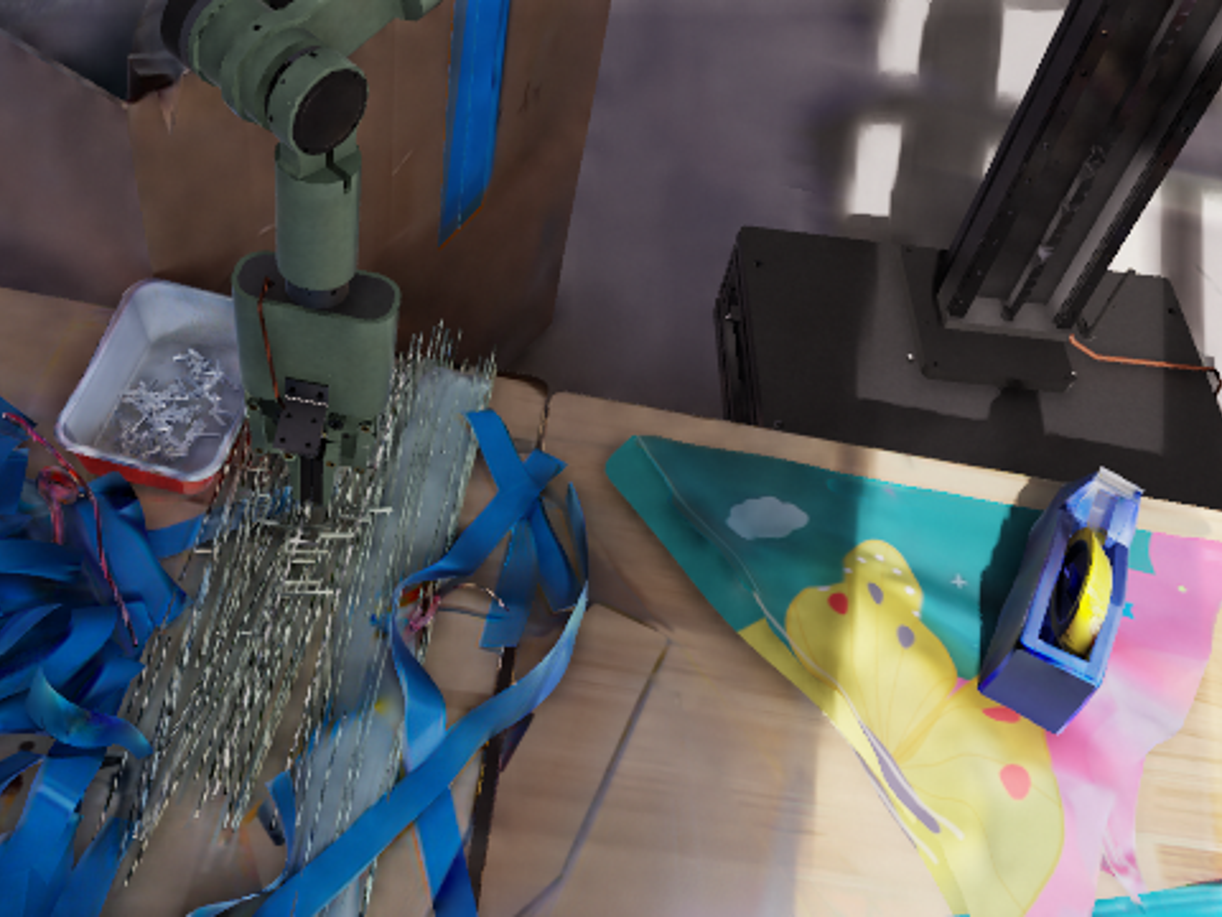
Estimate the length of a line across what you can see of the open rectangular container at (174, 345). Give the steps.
True span ≈ 12.3 cm
Edge pixels: (94, 349), (239, 427)
Apparent span = √((239 - 94)² + (427 - 349)²) = 165 px
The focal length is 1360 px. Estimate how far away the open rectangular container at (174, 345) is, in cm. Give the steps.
Depth = focal length · true span / apparent span = 1360 · 12.3 / 165 = 101.4 cm
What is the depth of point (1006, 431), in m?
1.407
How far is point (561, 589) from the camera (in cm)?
99.5
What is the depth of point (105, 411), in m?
0.997
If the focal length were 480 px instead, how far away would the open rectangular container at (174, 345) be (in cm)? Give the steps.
Depth = focal length · true span / apparent span = 480 · 12.3 / 165 = 35.8 cm
